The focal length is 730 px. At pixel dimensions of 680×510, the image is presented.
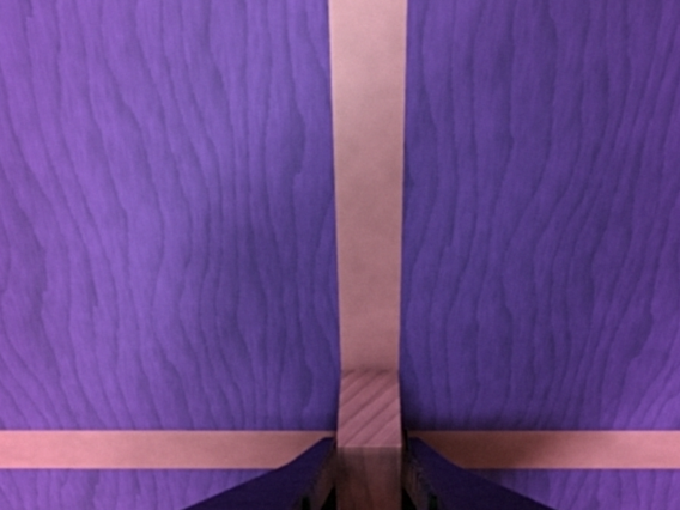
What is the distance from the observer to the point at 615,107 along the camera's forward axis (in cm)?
14.0

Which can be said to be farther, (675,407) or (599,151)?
(675,407)

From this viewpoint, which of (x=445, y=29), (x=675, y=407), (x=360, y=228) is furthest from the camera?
(x=675, y=407)

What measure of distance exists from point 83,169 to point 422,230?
71mm

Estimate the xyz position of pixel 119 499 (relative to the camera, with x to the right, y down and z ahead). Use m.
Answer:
(-0.062, 0.069, 0.205)

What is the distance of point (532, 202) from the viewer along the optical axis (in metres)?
0.15

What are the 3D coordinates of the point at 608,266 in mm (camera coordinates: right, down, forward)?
(60, 3, 159)

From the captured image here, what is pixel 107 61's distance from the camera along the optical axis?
0.461 ft

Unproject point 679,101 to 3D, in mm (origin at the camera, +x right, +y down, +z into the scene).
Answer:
(66, -30, 139)

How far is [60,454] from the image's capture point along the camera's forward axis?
196 millimetres

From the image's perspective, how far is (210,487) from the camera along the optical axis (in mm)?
201

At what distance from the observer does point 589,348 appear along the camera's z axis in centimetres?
17.1

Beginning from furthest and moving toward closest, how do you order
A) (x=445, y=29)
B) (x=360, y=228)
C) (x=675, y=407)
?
(x=675, y=407), (x=360, y=228), (x=445, y=29)

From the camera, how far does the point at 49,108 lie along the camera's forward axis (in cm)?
14.6

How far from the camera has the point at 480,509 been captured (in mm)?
112

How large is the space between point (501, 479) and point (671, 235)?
0.08 metres

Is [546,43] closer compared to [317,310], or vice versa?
[546,43]

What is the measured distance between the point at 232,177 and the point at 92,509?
115 millimetres

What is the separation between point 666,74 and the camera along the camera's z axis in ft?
0.45

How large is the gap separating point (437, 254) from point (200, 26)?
0.07 meters

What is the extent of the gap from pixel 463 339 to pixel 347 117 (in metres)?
0.06

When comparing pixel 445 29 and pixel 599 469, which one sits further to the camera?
pixel 599 469
